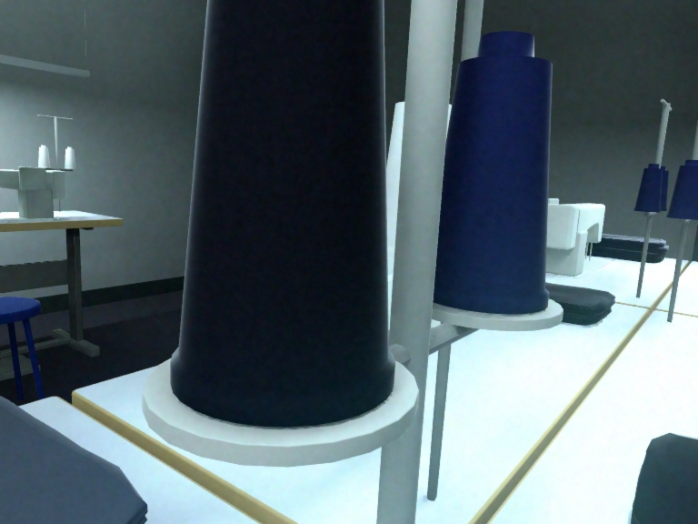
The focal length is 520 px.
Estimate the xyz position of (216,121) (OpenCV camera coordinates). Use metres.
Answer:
(-0.030, -0.032, 0.119)

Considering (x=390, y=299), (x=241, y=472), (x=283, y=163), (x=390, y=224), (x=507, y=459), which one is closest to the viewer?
(x=283, y=163)

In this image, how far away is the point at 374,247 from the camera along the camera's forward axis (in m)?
0.128

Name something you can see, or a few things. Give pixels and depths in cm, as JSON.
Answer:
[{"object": "black cone", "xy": [284, 200], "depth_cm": 11.5}]

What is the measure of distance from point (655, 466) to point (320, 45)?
539mm

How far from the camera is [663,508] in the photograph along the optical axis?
43.0cm

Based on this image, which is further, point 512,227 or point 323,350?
point 512,227

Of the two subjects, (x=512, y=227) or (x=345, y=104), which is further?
(x=512, y=227)

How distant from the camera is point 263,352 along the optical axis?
0.386 ft

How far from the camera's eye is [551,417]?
2.242 ft

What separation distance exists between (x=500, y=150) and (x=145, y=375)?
2.196 feet

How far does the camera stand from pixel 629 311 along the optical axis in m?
1.290

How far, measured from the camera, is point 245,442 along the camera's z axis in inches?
4.40

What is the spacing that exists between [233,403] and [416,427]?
10.6cm

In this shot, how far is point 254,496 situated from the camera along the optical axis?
486 millimetres

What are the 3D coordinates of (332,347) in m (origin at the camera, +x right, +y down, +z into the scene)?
(-0.004, 0.020, 0.121)

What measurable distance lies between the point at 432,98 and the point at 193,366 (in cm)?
12.0

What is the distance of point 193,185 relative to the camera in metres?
0.130
